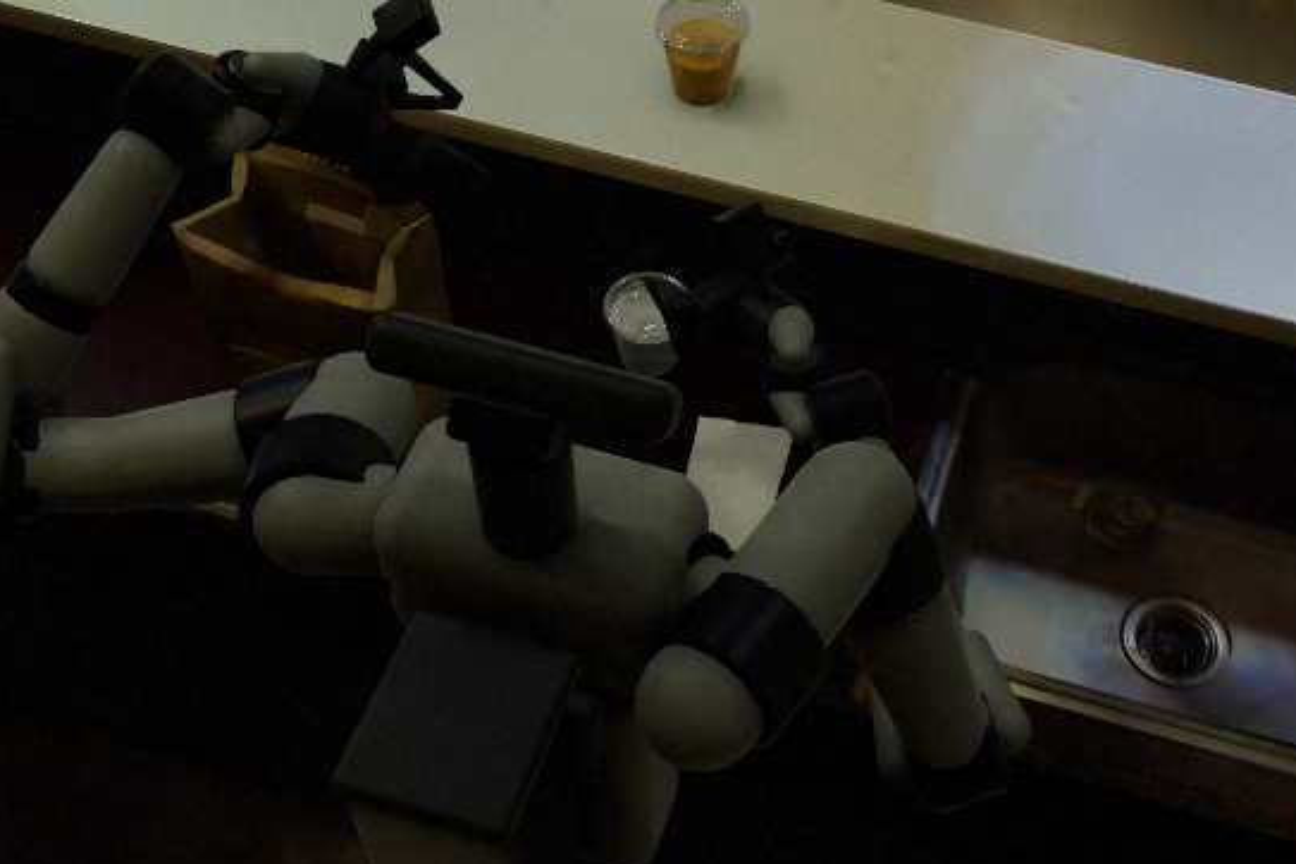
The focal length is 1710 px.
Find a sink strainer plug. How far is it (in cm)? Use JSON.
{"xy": [1118, 526], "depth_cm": 184.9}
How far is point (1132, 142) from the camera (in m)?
1.613
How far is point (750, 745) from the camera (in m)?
1.025
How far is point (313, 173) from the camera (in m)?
1.518
